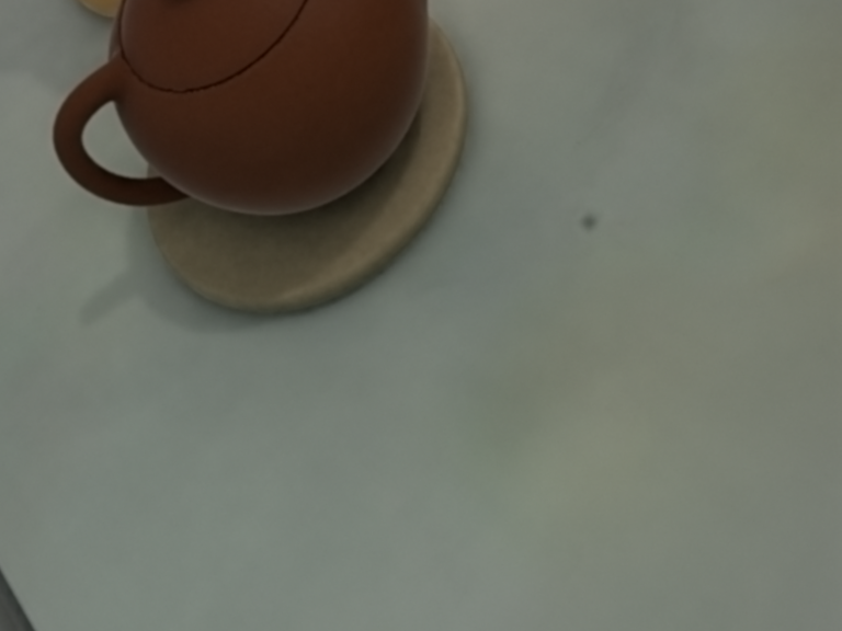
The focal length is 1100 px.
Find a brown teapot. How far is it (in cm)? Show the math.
Location: (354, 44)
Opposite edges: (111, 29), (428, 29)
Size in the image = 428 - 111 = 317 px
True size: about 8.3 cm
Distance from the camera = focal length * true size / size in the image = 1100 * 8.3 / 317 = 28.8 cm
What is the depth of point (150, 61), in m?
0.275
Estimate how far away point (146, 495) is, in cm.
32.0
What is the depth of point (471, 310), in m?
0.289
